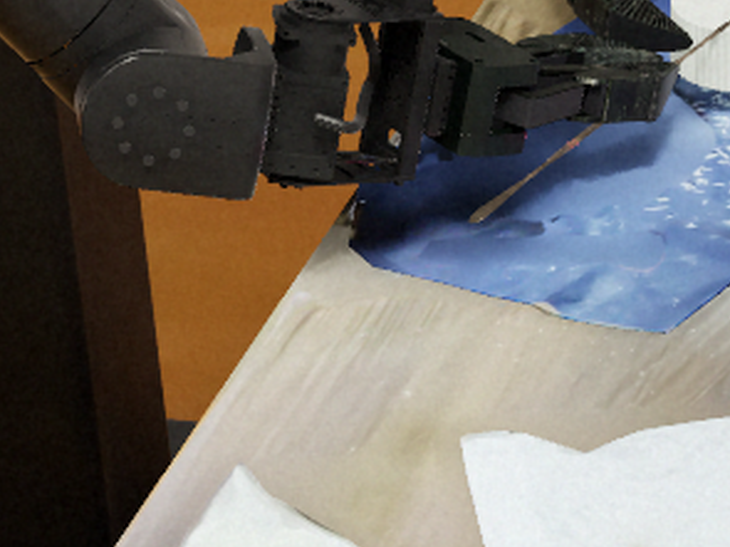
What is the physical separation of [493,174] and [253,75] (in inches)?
10.90

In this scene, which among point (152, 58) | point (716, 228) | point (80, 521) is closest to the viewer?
point (152, 58)

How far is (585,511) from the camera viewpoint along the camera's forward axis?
194.8cm

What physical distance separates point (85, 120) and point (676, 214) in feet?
1.244

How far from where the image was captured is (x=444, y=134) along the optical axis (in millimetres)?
2142

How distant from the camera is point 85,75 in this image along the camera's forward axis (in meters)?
2.031

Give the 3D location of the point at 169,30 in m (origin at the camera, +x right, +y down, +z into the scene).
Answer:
(-0.104, -0.130, 2.047)

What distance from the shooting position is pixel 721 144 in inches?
89.07

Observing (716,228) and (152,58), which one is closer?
(152,58)

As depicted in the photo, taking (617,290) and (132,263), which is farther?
(132,263)

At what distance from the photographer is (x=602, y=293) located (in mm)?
2129

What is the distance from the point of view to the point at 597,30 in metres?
2.295

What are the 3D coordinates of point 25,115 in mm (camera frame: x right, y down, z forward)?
(-211, -99, 2387)

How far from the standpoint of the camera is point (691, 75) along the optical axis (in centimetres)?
228.3

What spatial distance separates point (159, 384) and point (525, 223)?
506 millimetres

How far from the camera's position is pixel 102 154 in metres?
2.017

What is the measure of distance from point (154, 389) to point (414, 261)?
19.37 inches
